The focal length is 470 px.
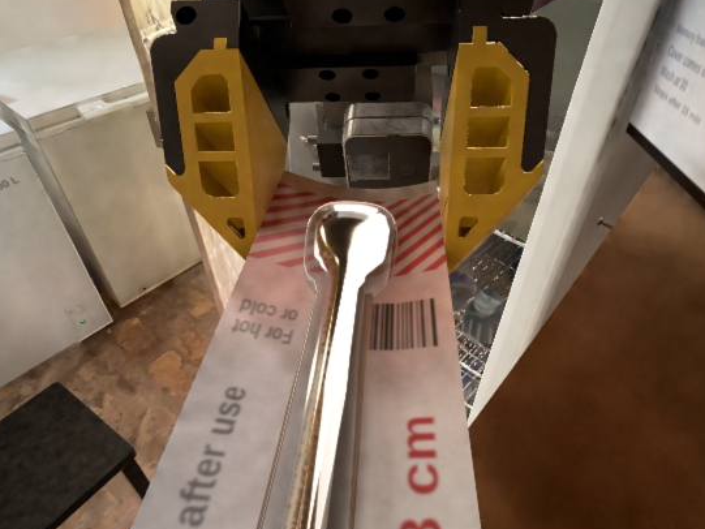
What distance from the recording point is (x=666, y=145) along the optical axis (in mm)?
353

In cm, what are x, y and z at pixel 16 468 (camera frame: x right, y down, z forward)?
(-78.2, 47.6, 111.3)

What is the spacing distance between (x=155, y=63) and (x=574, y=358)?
0.219m

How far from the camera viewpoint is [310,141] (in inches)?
9.00

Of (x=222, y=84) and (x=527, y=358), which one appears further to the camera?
(x=527, y=358)

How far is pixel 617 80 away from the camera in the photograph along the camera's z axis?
1.221 feet

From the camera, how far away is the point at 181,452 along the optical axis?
0.275 feet

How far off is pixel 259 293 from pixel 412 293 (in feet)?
0.128

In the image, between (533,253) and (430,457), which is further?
(533,253)

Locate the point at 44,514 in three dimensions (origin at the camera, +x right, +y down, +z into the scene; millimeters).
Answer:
(-669, 545, 1037)

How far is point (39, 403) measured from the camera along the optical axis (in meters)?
1.243

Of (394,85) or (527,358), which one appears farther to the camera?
(527,358)

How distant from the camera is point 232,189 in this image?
6.33 inches

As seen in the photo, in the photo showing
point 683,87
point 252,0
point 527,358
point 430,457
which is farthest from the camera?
point 683,87

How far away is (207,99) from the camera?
144 mm

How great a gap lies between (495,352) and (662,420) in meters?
0.423

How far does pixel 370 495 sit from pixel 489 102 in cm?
11.5

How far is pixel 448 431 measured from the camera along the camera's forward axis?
3.43 inches

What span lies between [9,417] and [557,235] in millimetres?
1366

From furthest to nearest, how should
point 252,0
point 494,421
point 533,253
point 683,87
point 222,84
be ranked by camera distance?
point 533,253 → point 683,87 → point 494,421 → point 252,0 → point 222,84

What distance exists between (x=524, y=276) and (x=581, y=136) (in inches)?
6.77

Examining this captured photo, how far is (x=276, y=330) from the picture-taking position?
11.2 centimetres

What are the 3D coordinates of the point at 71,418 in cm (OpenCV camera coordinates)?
(-71.1, 39.2, 120.9)
